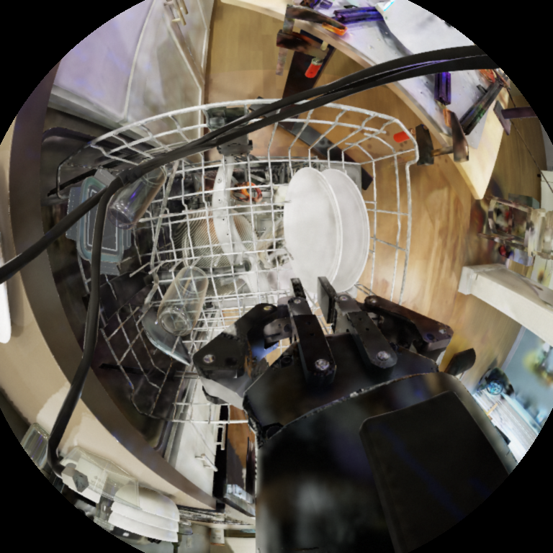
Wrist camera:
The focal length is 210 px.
From where the picture was taken, the spot at pixel (349,347) is about 88 mm away.
From where the picture was taken, the clear glass at (172,316) is about 279 mm away.
From where the picture was taken, the spot at pixel (160,425) is about 334 mm away.
From where the picture was taken, the spot at pixel (118,277) is about 351 mm away.
From where the picture was taken, the spot at pixel (274,397) is about 65 mm away.
From where the picture was taken, the spot at pixel (365,377) is about 70 mm away.
In the comparison between the spot at pixel (281,48) and the spot at pixel (129,454), the closer to the camera is the spot at pixel (129,454).
